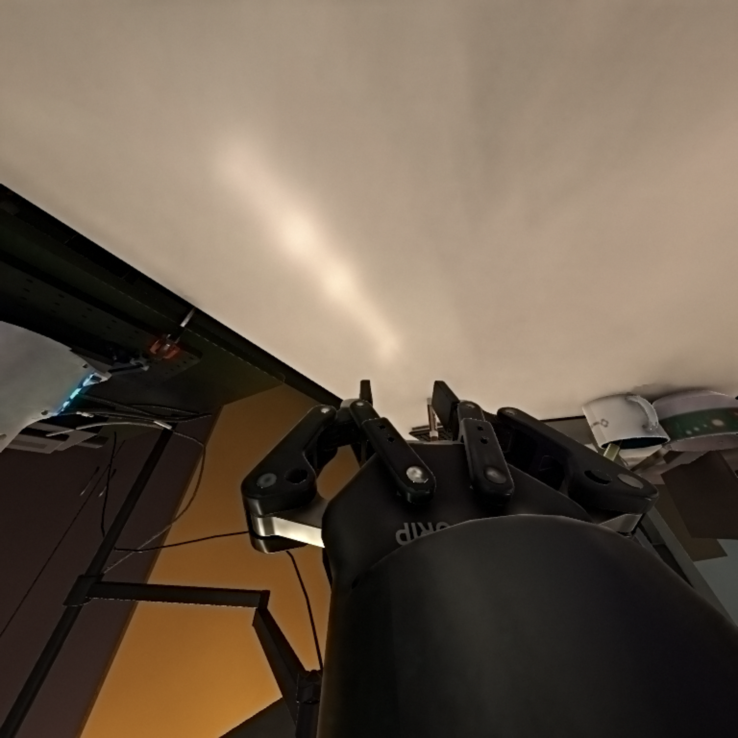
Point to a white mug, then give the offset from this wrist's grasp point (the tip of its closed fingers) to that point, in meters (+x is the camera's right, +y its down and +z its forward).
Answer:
(629, 414), offset (0.504, 0.076, 0.282)

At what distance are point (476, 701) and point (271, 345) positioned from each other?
1.393 feet

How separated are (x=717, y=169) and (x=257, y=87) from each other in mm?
359

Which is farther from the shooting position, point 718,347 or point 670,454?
point 670,454

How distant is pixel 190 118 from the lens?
0.560 ft

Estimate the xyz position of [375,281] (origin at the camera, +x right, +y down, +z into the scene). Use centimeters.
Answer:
(0.8, -10.9, 28.0)

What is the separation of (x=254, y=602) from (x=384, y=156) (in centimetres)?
73.9

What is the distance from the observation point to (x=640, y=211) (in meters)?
0.21

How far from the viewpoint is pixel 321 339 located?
0.38 meters

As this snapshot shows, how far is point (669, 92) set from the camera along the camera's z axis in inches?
5.92

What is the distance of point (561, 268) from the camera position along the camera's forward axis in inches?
10.06

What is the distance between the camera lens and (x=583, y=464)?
85 mm

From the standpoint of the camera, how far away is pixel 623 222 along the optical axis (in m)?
0.21

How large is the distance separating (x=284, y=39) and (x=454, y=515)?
0.887 ft

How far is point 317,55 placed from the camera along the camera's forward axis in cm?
14.5

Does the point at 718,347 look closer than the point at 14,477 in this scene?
Yes

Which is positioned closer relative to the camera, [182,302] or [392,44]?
[392,44]

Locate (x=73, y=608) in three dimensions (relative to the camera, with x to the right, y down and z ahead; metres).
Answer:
(-0.586, 0.475, 0.447)
